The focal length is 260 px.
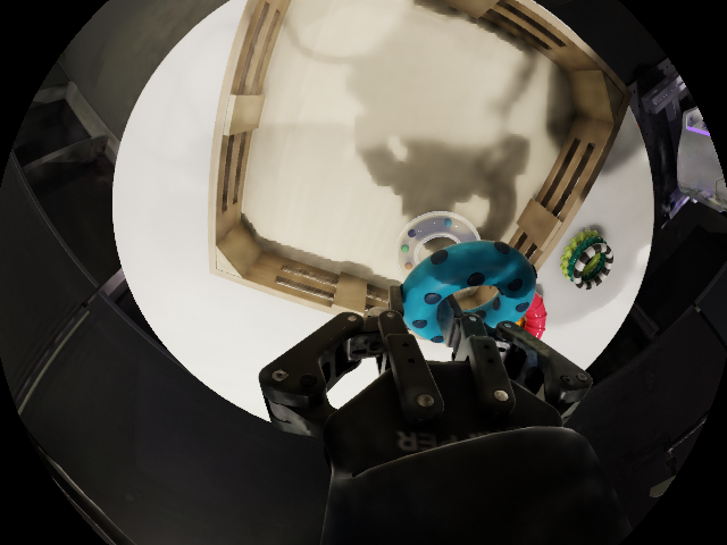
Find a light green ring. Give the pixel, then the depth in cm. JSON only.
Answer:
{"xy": [583, 236], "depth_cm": 20.4}

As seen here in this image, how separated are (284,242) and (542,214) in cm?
24.6

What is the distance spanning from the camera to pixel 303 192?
220 mm

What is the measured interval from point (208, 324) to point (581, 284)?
1.680ft

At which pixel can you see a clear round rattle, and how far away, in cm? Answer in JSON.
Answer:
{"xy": [436, 219], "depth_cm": 20.6}

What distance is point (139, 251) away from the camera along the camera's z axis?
28.0 cm

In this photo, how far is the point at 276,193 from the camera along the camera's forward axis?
22.2 centimetres

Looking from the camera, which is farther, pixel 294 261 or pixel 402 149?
pixel 294 261

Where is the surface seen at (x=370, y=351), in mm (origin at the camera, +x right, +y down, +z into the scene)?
(4, 38, 121)

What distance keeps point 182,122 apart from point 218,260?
150mm

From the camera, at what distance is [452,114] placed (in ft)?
0.56

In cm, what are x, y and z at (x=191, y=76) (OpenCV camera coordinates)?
(-16.3, -18.5, 15.3)

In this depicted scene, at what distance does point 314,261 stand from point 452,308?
0.17 meters

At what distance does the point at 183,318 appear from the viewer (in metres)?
0.35

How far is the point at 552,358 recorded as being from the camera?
8.7 cm

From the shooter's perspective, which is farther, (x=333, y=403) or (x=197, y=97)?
(x=333, y=403)

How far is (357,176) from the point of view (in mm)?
209

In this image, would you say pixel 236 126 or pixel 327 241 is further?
pixel 327 241

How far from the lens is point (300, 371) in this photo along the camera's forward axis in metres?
0.08
